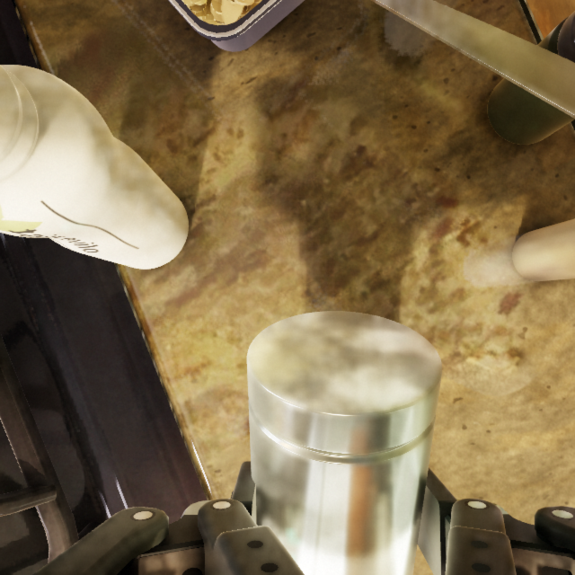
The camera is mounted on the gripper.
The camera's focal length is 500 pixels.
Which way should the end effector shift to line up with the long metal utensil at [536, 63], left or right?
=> right
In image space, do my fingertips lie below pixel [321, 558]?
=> no
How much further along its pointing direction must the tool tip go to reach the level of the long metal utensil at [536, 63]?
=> 1.0 in
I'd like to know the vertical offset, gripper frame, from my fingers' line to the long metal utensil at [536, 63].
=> up 6.4 in
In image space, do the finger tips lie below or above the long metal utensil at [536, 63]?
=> below
